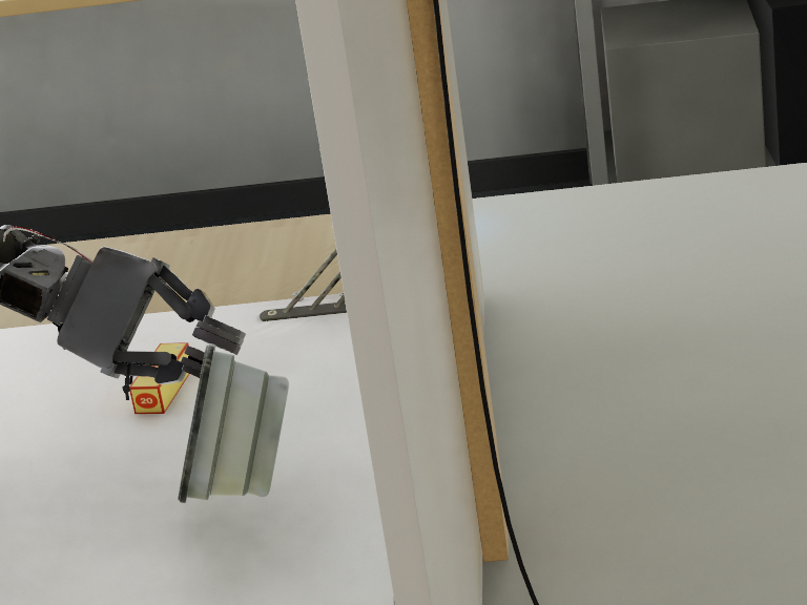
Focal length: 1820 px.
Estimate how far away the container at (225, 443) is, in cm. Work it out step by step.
Physical span ≈ 9.1 cm
Edge pixels: (223, 495), (247, 364)
Span in the image = √((247 - 223)² + (495 - 364)²) = 133 px
Depth = focal length × physical span / span in the image = 1820 × 9.1 / 133 = 124.5 cm
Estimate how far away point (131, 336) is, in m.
1.35
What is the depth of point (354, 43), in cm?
81.8
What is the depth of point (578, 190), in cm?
191.2
